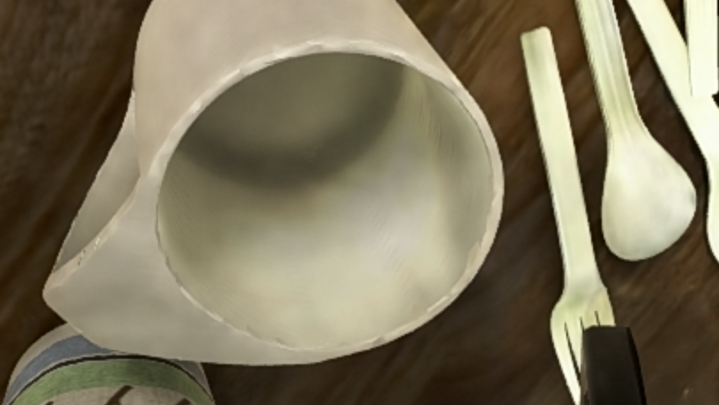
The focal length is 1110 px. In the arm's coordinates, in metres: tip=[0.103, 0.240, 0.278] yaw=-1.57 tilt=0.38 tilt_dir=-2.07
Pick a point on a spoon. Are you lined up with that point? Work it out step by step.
Spoon: at (655, 190)
Spot straight below the gripper: (407, 9)
Offset right in the image ≈ 0.085 m
Offset up in the image ≈ -0.069 m
Image right, in the arm's axes = (cos(yaw), sin(yaw)) = (cos(-1.57), sin(-1.57)) = (0.001, -1.000)
Image up, in the arm's axes = (-sin(yaw), cos(yaw)) = (1.000, 0.001)
Move = offset right × image right + offset up × image up = 0.085 × (0.001, -1.000) + (-0.069) × (1.000, 0.001) = (-0.069, -0.085) m
New position = tip + move = (0.103, 0.240) + (-0.069, -0.085) = (0.034, 0.155) m
Length of the move = √((-0.069)² + (-0.085)²) = 0.109 m
Lined up (within 0.02 m)? 0.109 ≥ 0.02, so no
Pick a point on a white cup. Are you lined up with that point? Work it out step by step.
White cup: at (318, 166)
Spot straight below the gripper: (407, 9)
Offset right in the image ≈ -0.031 m
Offset up in the image ≈ -0.045 m
Image right, in the arm's axes = (cos(yaw), sin(yaw)) = (cos(-1.57), sin(-1.57)) = (0.001, -1.000)
Image up, in the arm's axes = (-sin(yaw), cos(yaw)) = (1.000, 0.001)
Move = offset right × image right + offset up × image up = -0.031 × (0.001, -1.000) + (-0.045) × (1.000, 0.001) = (-0.045, 0.031) m
New position = tip + move = (0.103, 0.240) + (-0.045, 0.031) = (0.058, 0.271) m
Length of the move = √((-0.045)² + 0.031²) = 0.055 m
Lined up (within 0.02 m)? 0.055 ≥ 0.02, so no
